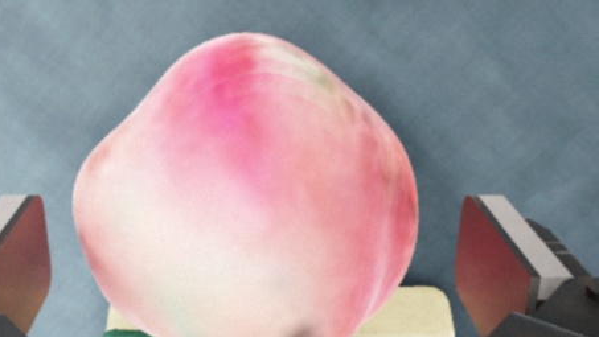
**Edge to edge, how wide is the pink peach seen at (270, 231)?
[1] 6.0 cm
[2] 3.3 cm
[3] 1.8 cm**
1

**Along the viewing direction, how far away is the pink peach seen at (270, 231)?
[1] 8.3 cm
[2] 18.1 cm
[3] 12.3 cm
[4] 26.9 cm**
3

